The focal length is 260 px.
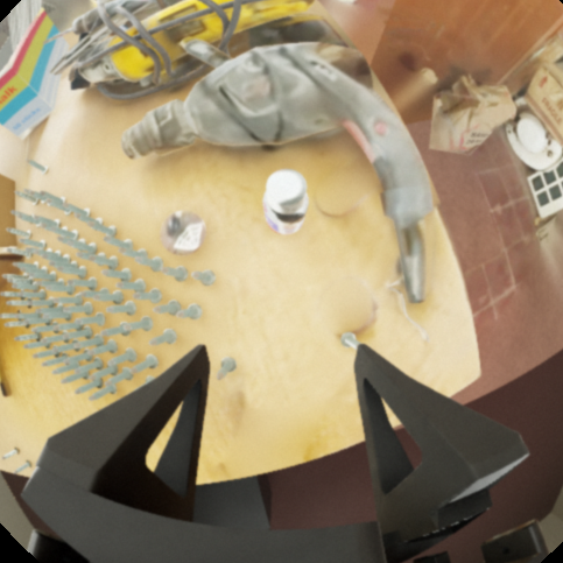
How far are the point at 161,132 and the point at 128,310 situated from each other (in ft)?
0.53

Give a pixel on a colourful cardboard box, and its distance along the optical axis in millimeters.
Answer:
[44, 108], 224 millimeters

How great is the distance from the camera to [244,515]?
668 millimetres

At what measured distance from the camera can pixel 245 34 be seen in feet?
0.73

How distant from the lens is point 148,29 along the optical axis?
14.9 cm

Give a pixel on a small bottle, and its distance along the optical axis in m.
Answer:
[286,223], 0.188 m

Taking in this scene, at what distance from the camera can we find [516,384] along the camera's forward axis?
932mm

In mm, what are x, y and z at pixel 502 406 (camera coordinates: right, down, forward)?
(1150, 671, 927)

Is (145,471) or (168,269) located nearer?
(145,471)

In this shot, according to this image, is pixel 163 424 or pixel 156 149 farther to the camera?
pixel 156 149

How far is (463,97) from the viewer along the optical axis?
2.278ft

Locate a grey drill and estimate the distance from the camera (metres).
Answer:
(251, 111), 0.172 metres

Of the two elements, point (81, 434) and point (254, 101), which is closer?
point (81, 434)

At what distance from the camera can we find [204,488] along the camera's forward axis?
67.4cm

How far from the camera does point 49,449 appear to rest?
3.3cm

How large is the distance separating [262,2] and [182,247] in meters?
0.26

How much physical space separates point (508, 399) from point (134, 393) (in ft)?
5.33

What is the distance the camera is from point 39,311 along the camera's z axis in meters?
0.18

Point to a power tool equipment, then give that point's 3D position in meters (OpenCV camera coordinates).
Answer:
(229, 27), at (-0.052, -0.236, 0.161)

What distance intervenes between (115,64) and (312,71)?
0.21 meters

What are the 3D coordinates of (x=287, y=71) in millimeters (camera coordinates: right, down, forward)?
(3, -156, 153)
